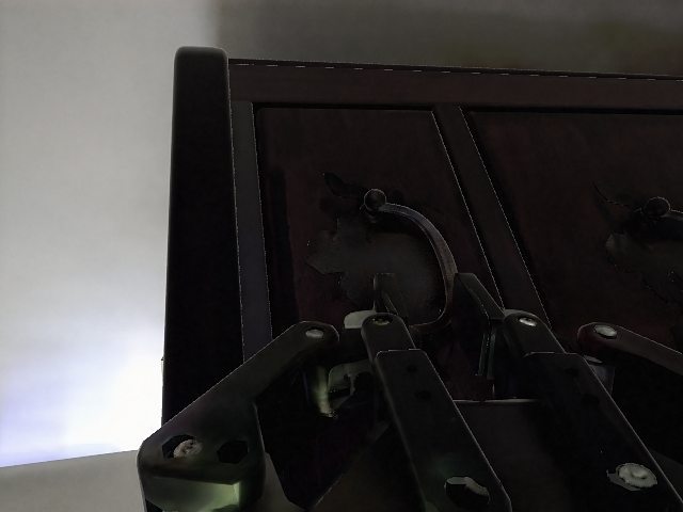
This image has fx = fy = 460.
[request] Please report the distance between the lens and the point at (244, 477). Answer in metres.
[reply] 0.076 m
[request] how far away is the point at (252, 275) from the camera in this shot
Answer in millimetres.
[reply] 181 mm
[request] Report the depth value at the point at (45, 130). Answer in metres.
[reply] 0.345 m
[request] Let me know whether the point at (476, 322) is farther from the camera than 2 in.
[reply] Yes
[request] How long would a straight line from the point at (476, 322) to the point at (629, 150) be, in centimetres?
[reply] 18.5 cm
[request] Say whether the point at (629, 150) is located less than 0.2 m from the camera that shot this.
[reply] No
